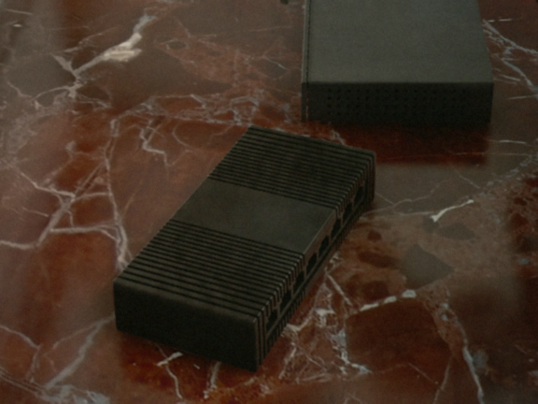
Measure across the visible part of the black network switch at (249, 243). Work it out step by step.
Physical size ~ 7.1 cm
Edge pixels: (185, 200), (312, 286)
Size in pixels = sqrt((312 - 185)**2 + (286 - 200)**2) = 153 px
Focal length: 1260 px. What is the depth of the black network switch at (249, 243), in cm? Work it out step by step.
Depth = focal length * physical size / size in pixels = 1260 * 7.1 / 153 = 58.5 cm
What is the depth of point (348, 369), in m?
0.52
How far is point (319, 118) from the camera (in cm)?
67.7
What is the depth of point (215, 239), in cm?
55.3
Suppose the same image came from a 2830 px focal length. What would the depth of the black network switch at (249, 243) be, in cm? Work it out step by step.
Depth = focal length * physical size / size in pixels = 2830 * 7.1 / 153 = 131.3 cm
